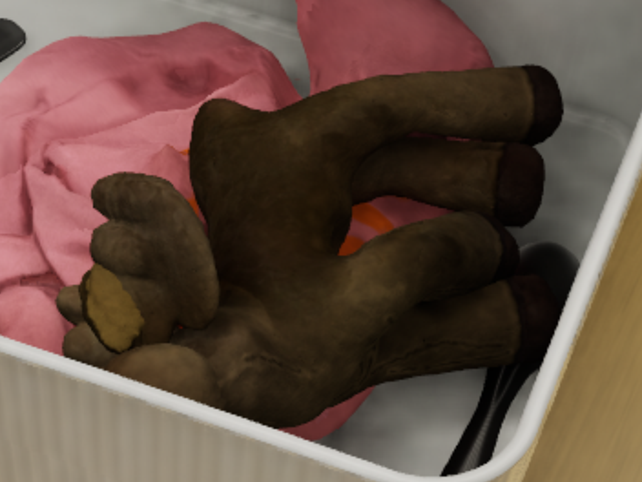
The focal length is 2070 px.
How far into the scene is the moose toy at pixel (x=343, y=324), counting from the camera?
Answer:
About 62.0 cm.
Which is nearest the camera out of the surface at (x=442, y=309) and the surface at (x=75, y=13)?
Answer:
The surface at (x=442, y=309).
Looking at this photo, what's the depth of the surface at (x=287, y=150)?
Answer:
About 65.5 cm.
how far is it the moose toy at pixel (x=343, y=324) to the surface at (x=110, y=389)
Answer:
About 13.7 cm.
